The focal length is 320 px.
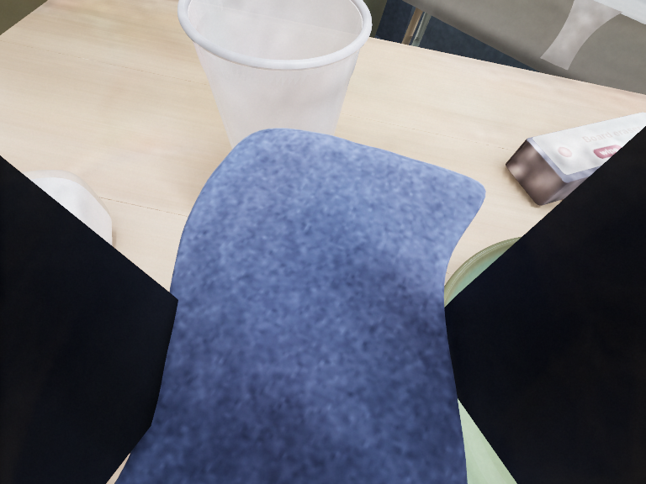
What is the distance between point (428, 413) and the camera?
0.218ft

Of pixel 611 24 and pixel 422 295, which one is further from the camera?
pixel 611 24

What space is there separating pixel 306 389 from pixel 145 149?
270mm

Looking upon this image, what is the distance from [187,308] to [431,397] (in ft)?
0.191

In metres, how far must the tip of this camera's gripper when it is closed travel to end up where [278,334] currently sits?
0.019

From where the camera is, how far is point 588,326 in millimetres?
39

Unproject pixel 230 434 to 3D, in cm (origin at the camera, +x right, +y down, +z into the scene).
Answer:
(-1.9, 3.9, 6.5)

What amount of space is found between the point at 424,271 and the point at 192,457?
0.064 m

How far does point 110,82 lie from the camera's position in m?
0.303

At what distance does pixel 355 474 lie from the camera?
62 millimetres

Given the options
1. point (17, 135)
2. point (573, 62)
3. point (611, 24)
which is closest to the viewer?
point (17, 135)

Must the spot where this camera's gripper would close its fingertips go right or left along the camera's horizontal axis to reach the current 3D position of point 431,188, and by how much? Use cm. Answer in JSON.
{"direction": "right", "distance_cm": 3.4}

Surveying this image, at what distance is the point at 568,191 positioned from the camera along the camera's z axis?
0.868 feet

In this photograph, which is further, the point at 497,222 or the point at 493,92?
the point at 493,92

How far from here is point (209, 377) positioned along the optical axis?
0.069 metres

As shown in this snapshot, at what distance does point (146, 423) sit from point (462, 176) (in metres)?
0.097

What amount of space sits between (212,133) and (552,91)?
37.9 cm

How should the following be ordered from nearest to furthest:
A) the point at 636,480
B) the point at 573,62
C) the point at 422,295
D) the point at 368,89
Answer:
the point at 636,480, the point at 422,295, the point at 368,89, the point at 573,62

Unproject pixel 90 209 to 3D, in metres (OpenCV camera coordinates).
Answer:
(-0.140, -0.019, 0.190)

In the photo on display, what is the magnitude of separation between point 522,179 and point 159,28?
41.0 cm

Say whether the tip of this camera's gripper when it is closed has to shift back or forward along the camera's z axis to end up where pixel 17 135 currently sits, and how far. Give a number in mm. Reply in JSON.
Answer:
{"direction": "forward", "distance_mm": 171}

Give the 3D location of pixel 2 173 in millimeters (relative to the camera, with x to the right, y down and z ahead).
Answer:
(-36, -8, 36)

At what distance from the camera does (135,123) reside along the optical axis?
28.0cm

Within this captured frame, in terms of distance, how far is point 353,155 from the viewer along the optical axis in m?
0.093

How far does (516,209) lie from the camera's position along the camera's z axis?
0.272m

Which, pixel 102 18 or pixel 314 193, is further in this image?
pixel 102 18

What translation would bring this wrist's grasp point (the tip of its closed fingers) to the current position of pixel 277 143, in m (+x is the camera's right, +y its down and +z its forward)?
(-0.011, -0.056, 0.005)
